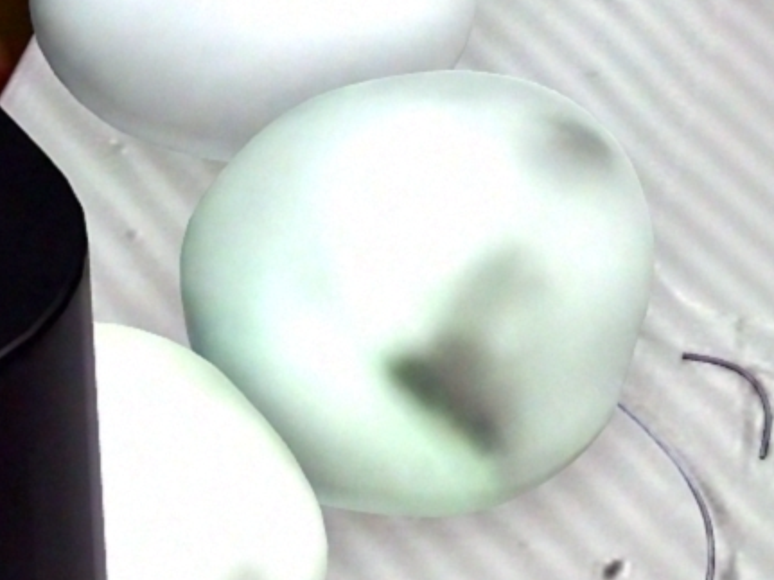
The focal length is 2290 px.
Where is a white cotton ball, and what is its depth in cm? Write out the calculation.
Pixel: (311, 266)
Edge pixels: (292, 109), (578, 455)
Apparent size = √((578 − 292)² + (455 − 109)²) = 449 px
Actual size ≈ 5.5 cm
Distance from the camera = focal length × actual size / apparent size = 2290 × 5.5 / 449 = 28.1 cm
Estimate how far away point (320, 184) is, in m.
0.268
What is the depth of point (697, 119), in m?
0.345
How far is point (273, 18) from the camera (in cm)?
30.4
